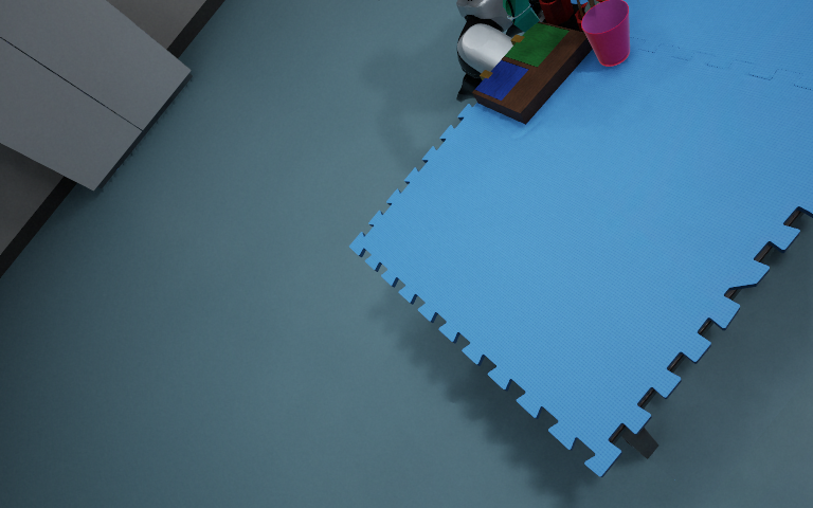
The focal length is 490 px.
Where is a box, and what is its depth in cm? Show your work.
Location: (501, 90)
Endpoints: (494, 109), (566, 27)
Size in the image = sqrt((566 - 494)^2 + (109 - 27)^2) = 109 px
Real size: about 19.6 cm
Depth = focal length * real size / size in the image = 490 * 19.6 / 109 = 88.1 cm
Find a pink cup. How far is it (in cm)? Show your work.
Location: (604, 38)
Endpoints: (584, 33), (629, 33)
Size in the image = 629 - 584 = 45 px
Real size: about 7.4 cm
Depth = focal length * real size / size in the image = 490 * 7.4 / 45 = 80.6 cm
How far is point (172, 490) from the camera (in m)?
1.50
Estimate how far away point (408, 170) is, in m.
1.55
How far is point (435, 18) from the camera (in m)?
1.83
